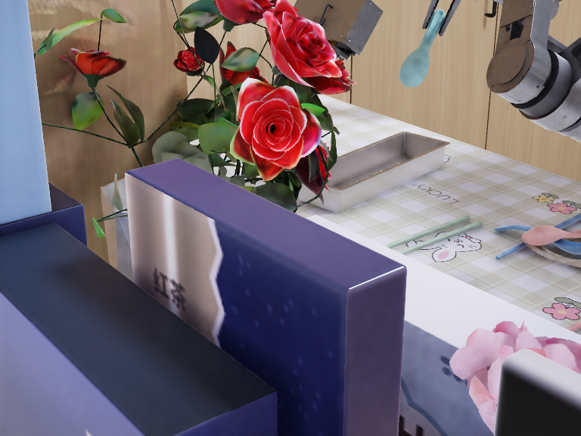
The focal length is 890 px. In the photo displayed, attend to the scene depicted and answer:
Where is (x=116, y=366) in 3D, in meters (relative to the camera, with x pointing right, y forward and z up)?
(-0.096, 0.496, -0.083)

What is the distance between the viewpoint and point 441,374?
1.893 ft

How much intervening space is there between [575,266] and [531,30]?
0.345m

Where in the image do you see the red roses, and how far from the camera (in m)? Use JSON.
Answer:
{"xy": [252, 137], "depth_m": 0.712}

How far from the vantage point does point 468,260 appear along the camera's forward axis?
3.773 ft

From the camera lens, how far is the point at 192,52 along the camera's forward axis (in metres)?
0.896

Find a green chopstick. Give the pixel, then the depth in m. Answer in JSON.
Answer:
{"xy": [454, 223], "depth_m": 1.244}

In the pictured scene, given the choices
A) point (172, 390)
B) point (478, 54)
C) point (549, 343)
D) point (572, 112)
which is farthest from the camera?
point (478, 54)

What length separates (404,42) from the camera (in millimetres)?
2016

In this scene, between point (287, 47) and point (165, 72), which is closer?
point (287, 47)

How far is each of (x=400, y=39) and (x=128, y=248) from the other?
123.0cm

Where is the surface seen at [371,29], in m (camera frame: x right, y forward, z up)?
(0.132, 1.454, 0.307)

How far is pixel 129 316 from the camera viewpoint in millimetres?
547

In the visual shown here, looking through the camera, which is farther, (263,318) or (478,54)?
(478,54)

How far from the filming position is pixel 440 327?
1.908 ft

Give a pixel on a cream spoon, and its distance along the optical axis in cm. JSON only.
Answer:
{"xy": [576, 263], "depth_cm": 112.0}

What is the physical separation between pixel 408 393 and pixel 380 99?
1477 mm

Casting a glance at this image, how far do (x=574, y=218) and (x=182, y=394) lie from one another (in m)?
0.909

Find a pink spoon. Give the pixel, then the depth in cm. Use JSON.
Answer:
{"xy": [551, 232], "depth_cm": 116.4}

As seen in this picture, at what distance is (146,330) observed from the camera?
1.746 ft

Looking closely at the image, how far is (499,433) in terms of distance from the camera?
0.663ft

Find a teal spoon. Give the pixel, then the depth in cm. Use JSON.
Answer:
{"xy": [413, 76], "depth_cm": 122.6}
